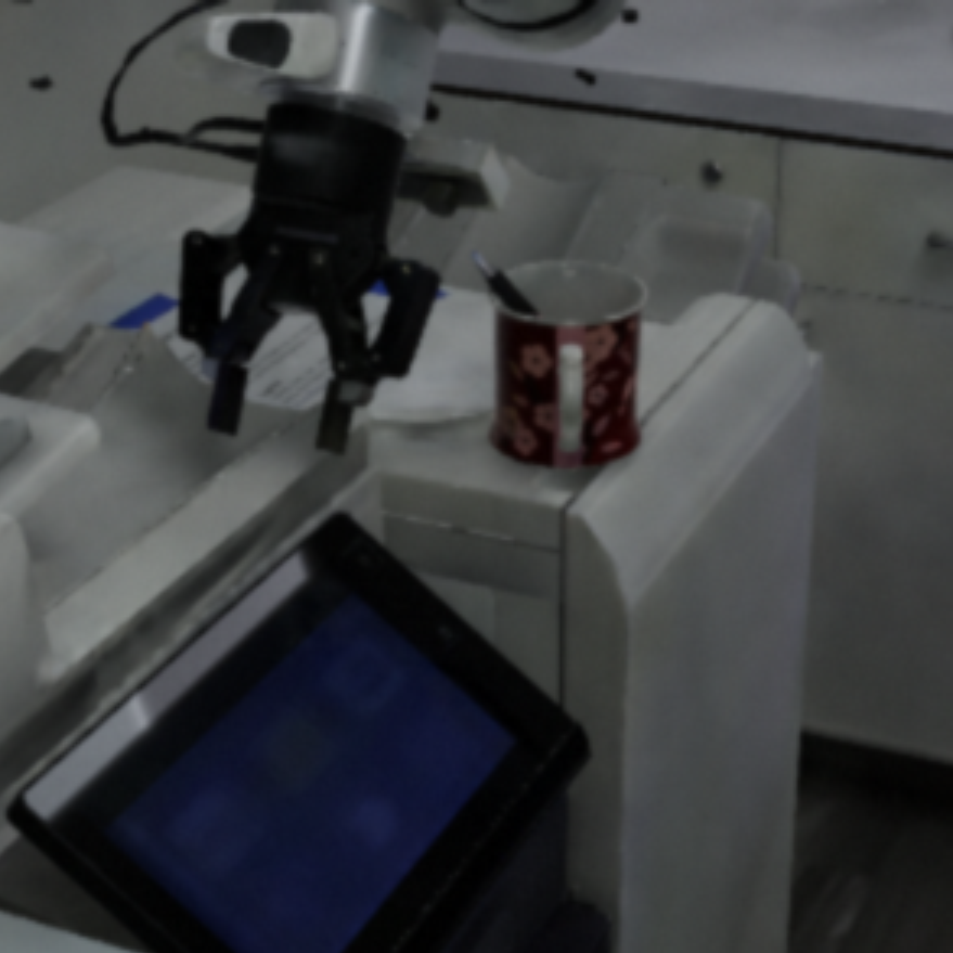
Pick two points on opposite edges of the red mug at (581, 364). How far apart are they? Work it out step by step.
Physical span ≈ 8.4 cm
Edges: (495, 364), (640, 364)
Apparent span = 640 − 495 = 145 px
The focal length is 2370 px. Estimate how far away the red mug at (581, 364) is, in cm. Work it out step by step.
Distance = focal length × physical span ÷ apparent span = 2370 × 8.4 ÷ 145 = 137.3 cm
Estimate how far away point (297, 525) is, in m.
1.265
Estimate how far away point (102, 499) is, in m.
1.260
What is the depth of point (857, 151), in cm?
244.1
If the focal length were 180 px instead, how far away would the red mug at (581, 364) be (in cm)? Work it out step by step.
Distance = focal length × physical span ÷ apparent span = 180 × 8.4 ÷ 145 = 10.4 cm
